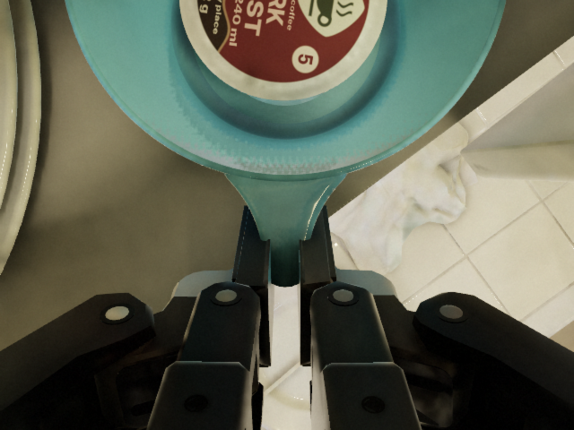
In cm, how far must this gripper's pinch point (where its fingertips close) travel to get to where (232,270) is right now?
3.1

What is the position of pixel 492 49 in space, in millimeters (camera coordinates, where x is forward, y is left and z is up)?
(190, -68, 55)

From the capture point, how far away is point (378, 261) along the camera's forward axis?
68.9cm

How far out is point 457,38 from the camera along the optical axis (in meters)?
0.139

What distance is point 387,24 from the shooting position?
0.181 metres

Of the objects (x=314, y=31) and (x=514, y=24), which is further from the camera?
(x=514, y=24)

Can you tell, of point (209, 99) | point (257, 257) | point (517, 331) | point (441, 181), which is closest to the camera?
point (517, 331)

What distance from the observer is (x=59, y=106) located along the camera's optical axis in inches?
7.44

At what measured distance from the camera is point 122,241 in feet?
0.632

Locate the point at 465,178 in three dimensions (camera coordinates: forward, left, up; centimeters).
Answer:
(68.1, -21.3, 4.3)

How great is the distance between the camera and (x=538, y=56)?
0.623ft

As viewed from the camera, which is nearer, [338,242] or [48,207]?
[48,207]

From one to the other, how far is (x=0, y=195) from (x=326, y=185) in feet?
0.302

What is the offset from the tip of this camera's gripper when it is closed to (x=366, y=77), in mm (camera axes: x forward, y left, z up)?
(32, -25, 50)

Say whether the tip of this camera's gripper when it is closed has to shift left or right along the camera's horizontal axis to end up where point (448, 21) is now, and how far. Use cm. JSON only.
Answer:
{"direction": "right", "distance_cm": 4.1}

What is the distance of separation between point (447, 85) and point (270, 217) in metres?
0.051

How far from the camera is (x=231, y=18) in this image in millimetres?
135

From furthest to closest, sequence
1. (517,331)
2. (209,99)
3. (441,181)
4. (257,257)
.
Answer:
(441,181), (209,99), (257,257), (517,331)

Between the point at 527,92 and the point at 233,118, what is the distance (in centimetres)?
58.9

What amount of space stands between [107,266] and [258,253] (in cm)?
9.0

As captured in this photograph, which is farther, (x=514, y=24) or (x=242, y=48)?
(x=514, y=24)

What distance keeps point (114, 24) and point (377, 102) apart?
0.077 m

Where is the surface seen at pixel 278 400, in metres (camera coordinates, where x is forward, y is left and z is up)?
(0.686, 0.010, -0.223)

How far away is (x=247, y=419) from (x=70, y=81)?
0.145 meters

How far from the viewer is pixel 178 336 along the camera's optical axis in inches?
4.01

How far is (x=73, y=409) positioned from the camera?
0.333 ft

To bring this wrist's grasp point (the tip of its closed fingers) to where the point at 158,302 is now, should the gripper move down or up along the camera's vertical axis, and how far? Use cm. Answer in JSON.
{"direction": "down", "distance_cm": 2.3}
